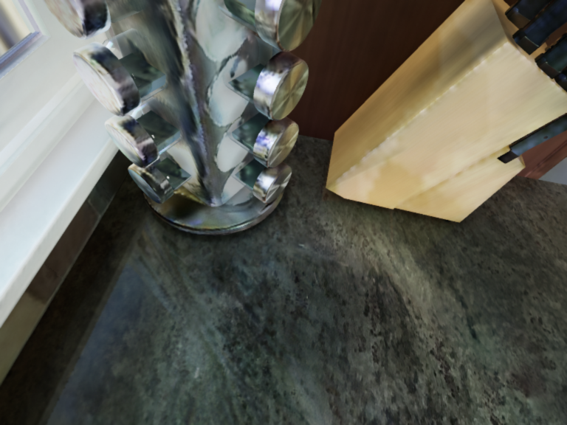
Looking at this photo, what's the depth of point [190, 202], in cm? Roughly is fine.
35 centimetres
need distance the wooden knife block near [431, 133] to point [418, 95]
Measure in cm. Roughly is fine.
4 centimetres
Is the wooden knife block near [431, 133] at less than 10 centimetres from the camera? Write 1 for yes and 0 for no.
0
What's the distance to point [119, 68] from the camera position, in cm? Roughly is fine.
19 centimetres
How far is point [190, 202] located from point [498, 46], in cm? Roughly is fine.
31 centimetres
Check whether the distance from the camera to point [418, 95] is below 39 centimetres. Write 1 for yes and 0 for no.
1
closer one? point [297, 29] / point [498, 46]
Point [297, 29]
